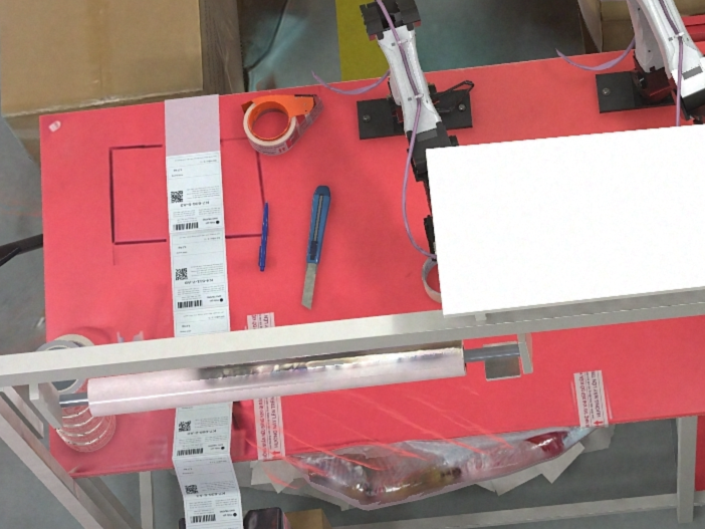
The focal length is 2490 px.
For this image, determine the depth of the white shipping label strip seen at (193, 178).
Options: 786cm | 1345cm | 268cm | 459cm
=> 459cm
For this image, determine the depth of the blue utility knife seen at (321, 196).
Options: 1170cm | 1881cm | 453cm | 728cm
=> 453cm
For this image, determine the depth of the spot at pixel (651, 27).
Options: 235cm | 418cm
=> 418cm
For this image, determine the depth of the clear plastic wrap seen at (405, 486).
Options: 209cm | 101cm | 894cm | 433cm
=> 433cm
